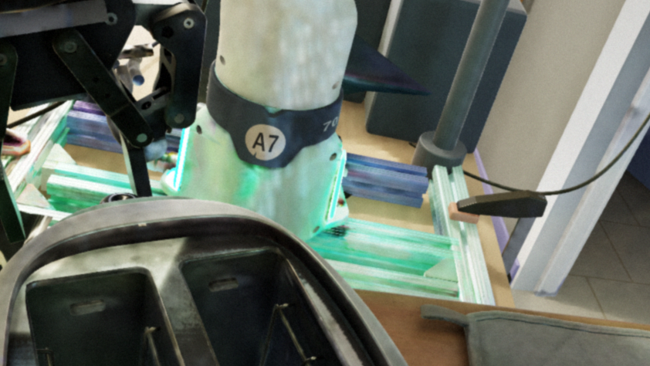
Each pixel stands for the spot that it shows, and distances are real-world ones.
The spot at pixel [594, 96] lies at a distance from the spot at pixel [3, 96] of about 1.582 meters.
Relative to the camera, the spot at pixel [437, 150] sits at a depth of 0.870 meters.
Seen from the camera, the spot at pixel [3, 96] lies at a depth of 0.287 meters.
